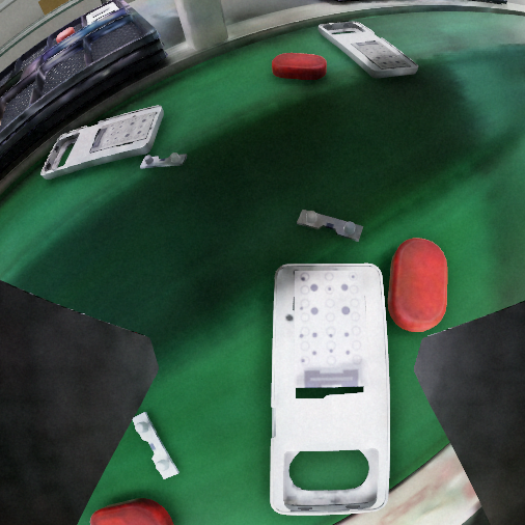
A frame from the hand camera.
Identify the one nearer the gripper fingertips: the red rounded block located at <421, 289> or the white rectangular casing located at <310, 417>. Answer in a sentence.
Checking the red rounded block located at <421, 289> against the white rectangular casing located at <310, 417>, the one nearer my gripper is the white rectangular casing.
How far are the fingers' ends from pixel <442, 293> in cm? Answer in a sentence.
The straight-line distance between the gripper tips and pixel <442, 293> is 11.8 cm.
Within 4.7 cm, is the end effector aimed at pixel <389, 343>? Return a boolean.
False
